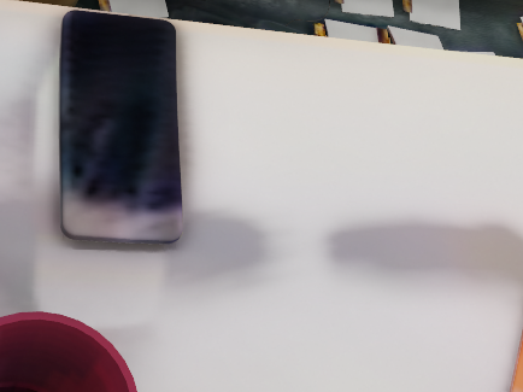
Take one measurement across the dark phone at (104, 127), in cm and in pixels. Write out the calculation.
True span ≈ 6.8 cm
Opposite edges: (59, 128), (178, 126)
Span in the image = √((178 - 59)² + (128 - 126)²) = 119 px
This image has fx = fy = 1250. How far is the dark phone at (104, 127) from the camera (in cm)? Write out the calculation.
Depth = focal length · true span / span in the image = 1250 · 6.8 / 119 = 71.4 cm
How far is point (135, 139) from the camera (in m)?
0.704
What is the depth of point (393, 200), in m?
0.754
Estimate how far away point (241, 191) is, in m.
0.723
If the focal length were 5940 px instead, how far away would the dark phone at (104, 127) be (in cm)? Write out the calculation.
Depth = focal length · true span / span in the image = 5940 · 6.8 / 119 = 339.4 cm
